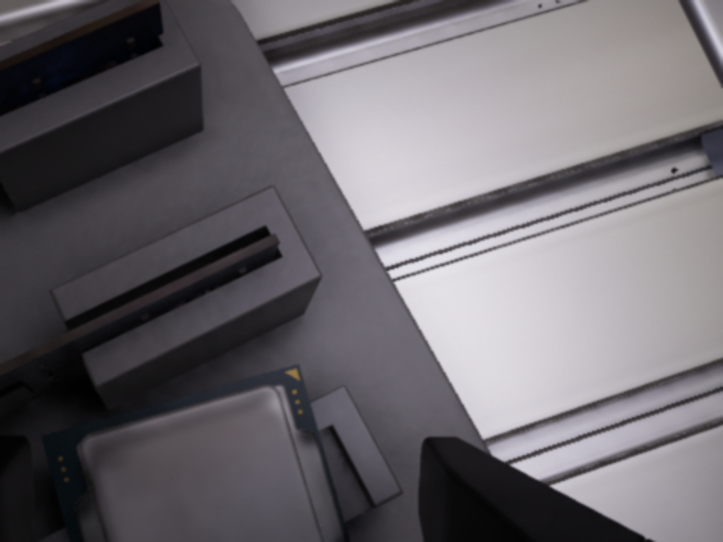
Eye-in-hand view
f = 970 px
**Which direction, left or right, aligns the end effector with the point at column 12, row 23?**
Left

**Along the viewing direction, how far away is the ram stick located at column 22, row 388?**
Approximately 130 mm

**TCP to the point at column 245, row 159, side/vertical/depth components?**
Right 3 mm, up 30 mm and forward 53 mm

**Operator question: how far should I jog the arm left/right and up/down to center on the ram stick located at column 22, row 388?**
Left 28 mm and up 6 mm

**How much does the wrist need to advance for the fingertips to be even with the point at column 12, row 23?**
Approximately 75 mm

